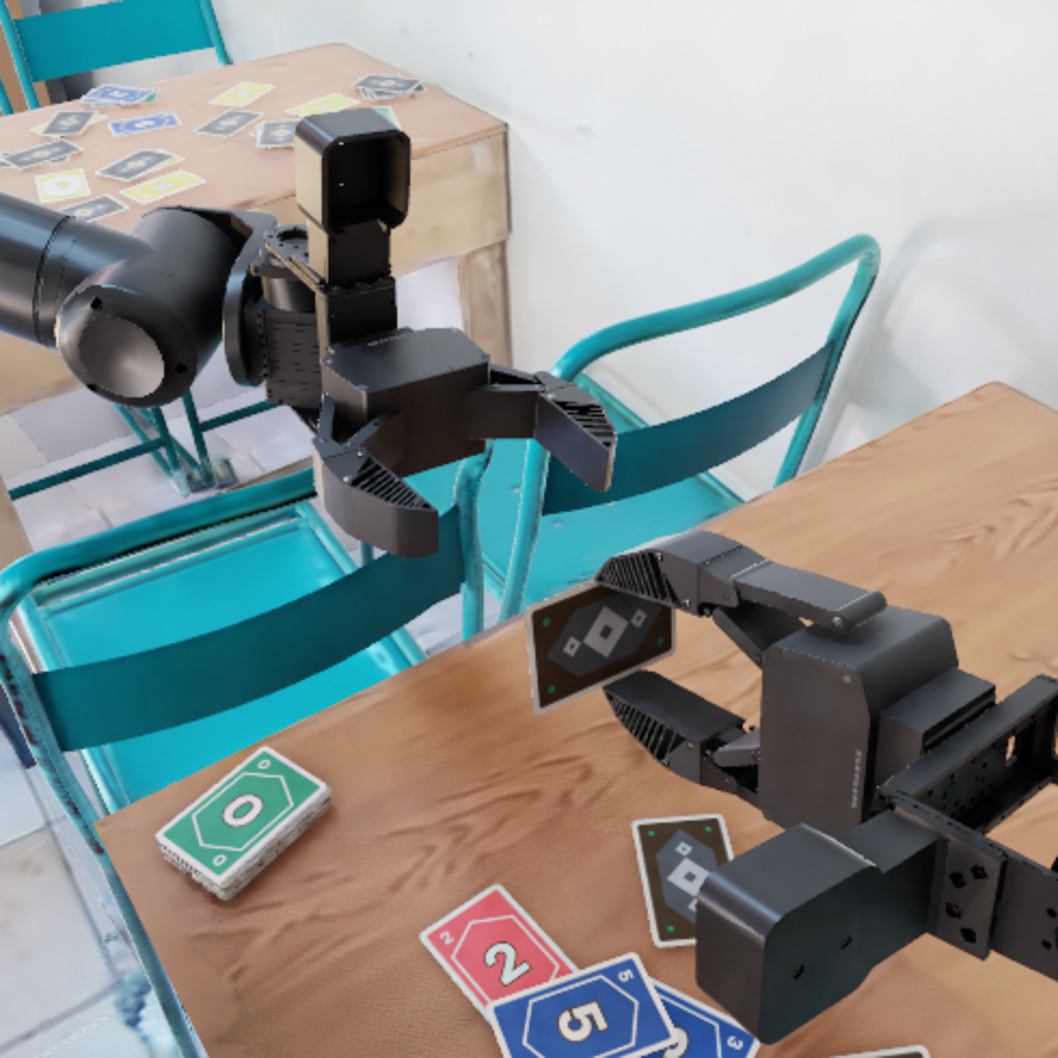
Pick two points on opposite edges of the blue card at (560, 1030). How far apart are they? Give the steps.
Actual size ≈ 8.3 cm
Endpoints: (503, 1052), (658, 994)
Size in the image = sqrt((658 - 503)^2 + (1052 - 994)^2) = 165 px
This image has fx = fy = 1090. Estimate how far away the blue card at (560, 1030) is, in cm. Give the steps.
Depth = focal length * actual size / size in the image = 1090 * 8.3 / 165 = 54.8 cm
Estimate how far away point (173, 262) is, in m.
0.61
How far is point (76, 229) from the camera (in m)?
0.60
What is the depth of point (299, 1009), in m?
0.55
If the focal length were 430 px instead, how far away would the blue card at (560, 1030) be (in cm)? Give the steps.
Depth = focal length * actual size / size in the image = 430 * 8.3 / 165 = 21.6 cm
